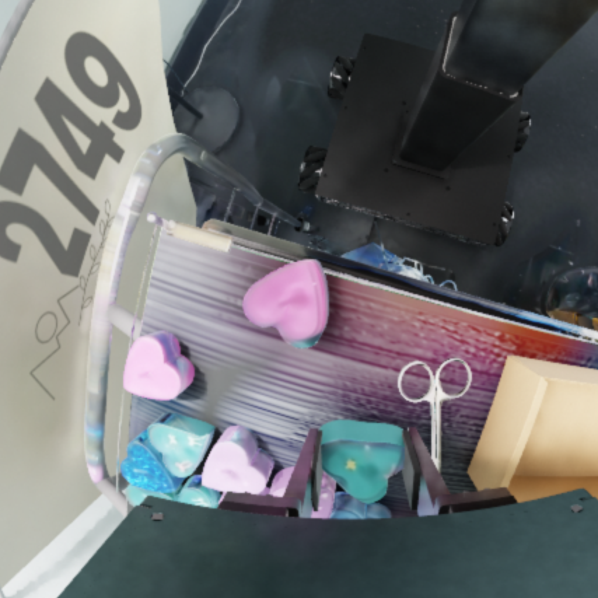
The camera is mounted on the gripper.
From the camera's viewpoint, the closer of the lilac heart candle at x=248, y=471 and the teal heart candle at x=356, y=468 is the teal heart candle.
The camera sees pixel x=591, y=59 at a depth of 41.0 in.
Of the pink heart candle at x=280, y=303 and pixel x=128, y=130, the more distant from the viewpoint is pixel x=128, y=130.
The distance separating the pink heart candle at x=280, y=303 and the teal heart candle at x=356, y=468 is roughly 3.7 in.
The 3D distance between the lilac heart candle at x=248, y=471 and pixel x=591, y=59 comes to 75.5 in.
